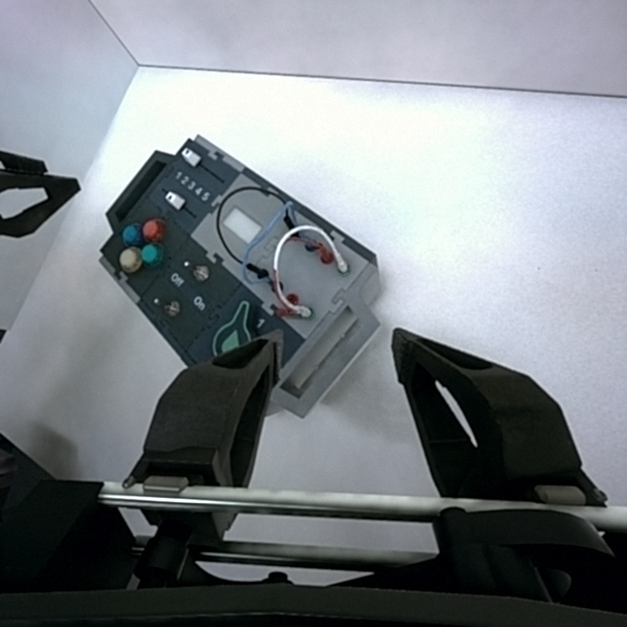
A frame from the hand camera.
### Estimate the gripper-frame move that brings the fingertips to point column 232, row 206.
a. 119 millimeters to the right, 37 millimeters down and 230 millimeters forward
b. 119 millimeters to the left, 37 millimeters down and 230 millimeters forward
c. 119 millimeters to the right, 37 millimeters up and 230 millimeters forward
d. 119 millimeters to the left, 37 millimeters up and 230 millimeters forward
d

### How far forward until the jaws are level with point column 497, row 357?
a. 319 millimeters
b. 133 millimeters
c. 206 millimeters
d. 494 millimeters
b

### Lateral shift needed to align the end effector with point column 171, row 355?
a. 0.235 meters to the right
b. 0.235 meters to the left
b

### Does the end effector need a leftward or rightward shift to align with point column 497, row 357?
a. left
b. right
b

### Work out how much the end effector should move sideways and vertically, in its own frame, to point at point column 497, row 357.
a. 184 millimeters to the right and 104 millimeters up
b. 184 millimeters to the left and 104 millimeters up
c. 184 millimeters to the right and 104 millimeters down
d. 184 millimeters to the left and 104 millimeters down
c

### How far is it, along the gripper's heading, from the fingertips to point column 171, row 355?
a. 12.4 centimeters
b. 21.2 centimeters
b

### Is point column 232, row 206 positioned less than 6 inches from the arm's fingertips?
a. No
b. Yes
a

